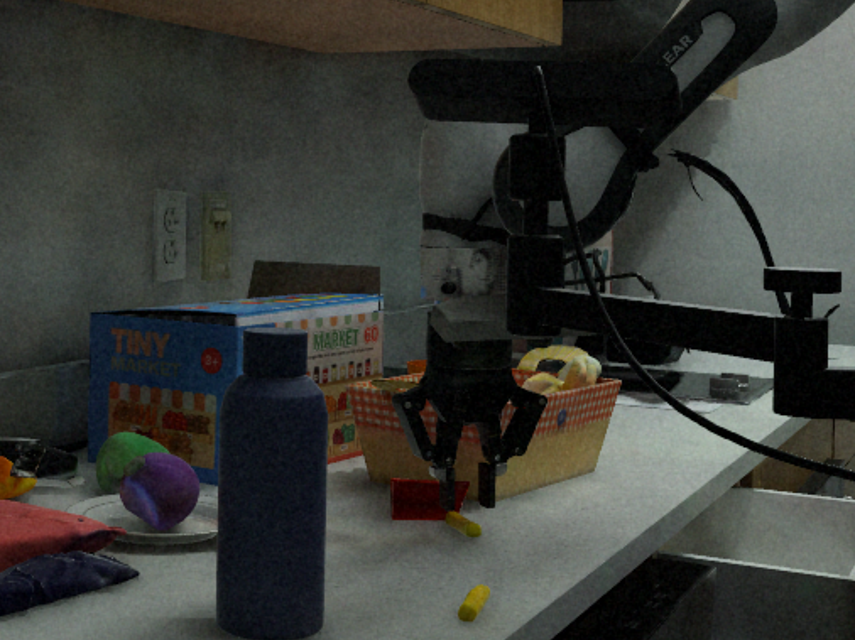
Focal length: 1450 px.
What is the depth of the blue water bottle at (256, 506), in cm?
96.2
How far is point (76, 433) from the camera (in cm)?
160.9
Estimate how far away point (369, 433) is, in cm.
145.3
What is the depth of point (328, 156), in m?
2.184
